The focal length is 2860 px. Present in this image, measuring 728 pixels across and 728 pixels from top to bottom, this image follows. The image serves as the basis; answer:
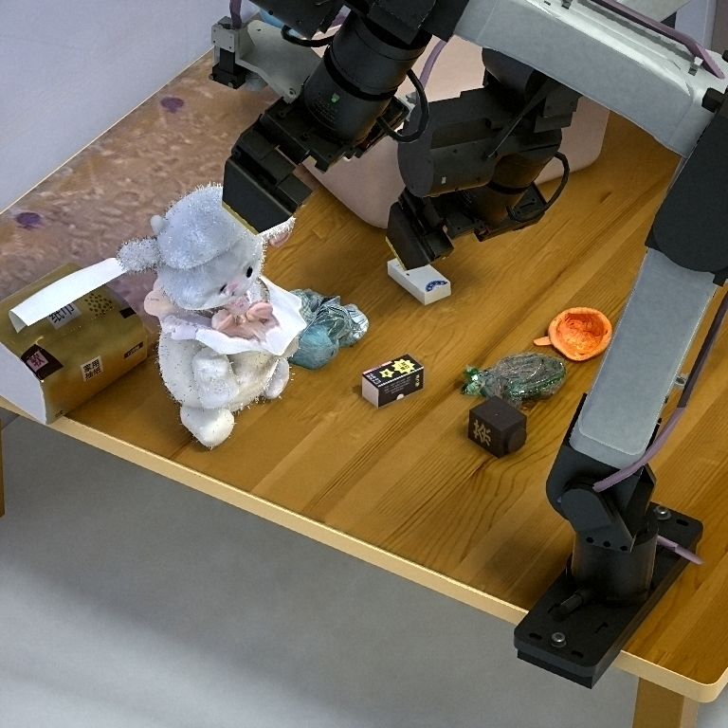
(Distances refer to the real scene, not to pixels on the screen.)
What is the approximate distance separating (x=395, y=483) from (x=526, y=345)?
0.224 meters

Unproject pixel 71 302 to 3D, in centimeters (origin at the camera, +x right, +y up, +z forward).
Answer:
(-24.4, 5.1, 238.5)

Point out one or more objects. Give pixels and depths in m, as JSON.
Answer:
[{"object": "small black printed box", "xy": [398, 385], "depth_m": 2.397}, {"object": "dark brown block", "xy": [508, 426], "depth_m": 2.336}, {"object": "gold tissue pack", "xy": [44, 316], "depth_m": 2.321}, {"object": "fluffy plush toy", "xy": [198, 258], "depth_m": 2.235}]

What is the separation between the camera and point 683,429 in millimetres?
2389

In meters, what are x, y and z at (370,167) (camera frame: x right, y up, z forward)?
(0.005, 0.176, 2.556)

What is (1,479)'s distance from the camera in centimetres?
260.1

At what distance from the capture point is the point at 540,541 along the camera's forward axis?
7.439 ft

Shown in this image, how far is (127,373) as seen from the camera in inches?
95.22

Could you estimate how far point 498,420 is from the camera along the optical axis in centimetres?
234.1

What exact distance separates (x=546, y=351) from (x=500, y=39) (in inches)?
23.23

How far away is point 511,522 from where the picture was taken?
2.284 m

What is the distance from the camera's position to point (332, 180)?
8.610 feet

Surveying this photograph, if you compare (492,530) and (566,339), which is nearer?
(492,530)

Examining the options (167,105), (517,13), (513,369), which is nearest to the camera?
(517,13)

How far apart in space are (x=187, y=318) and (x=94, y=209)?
366 mm

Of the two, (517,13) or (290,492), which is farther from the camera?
(290,492)

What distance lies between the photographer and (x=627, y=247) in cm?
259.8

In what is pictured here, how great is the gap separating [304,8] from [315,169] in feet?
2.295
